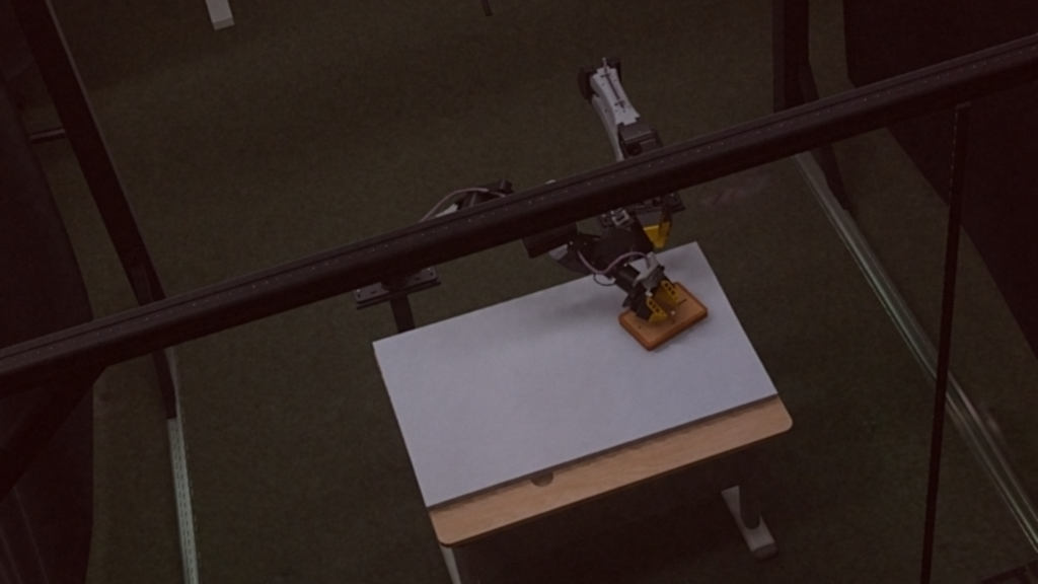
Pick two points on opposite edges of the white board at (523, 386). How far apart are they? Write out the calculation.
Actual size ≈ 79.9 cm
Endpoints: (400, 427), (736, 318)
Size in pixels = √((736 − 400)² + (427 − 318)²) = 353 px
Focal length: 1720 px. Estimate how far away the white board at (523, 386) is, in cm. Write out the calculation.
Depth = focal length × actual size ÷ size in pixels = 1720 × 79.9 ÷ 353 = 389.3 cm
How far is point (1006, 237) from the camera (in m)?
4.237
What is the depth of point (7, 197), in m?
3.946
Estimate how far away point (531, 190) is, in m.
2.124
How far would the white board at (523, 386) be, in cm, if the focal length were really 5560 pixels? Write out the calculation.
Depth = focal length × actual size ÷ size in pixels = 5560 × 79.9 ÷ 353 = 1258.5 cm
